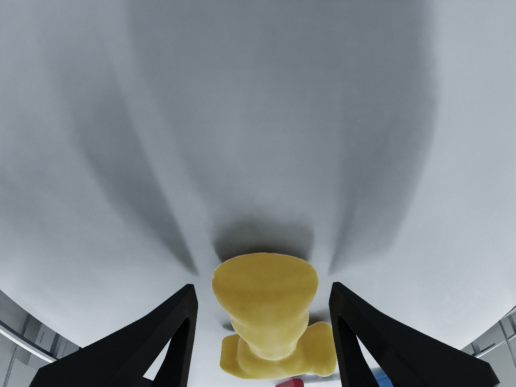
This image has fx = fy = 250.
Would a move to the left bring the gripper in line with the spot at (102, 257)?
Yep
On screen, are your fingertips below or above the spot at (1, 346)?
Above
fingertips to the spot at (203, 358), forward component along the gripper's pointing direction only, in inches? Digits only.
2.3
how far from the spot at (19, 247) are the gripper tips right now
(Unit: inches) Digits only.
6.6
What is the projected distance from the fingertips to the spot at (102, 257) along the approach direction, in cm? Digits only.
0.8
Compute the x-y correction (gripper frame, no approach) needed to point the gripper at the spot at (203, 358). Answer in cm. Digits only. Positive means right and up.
-6.2, -16.8
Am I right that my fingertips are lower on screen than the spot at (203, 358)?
Nope
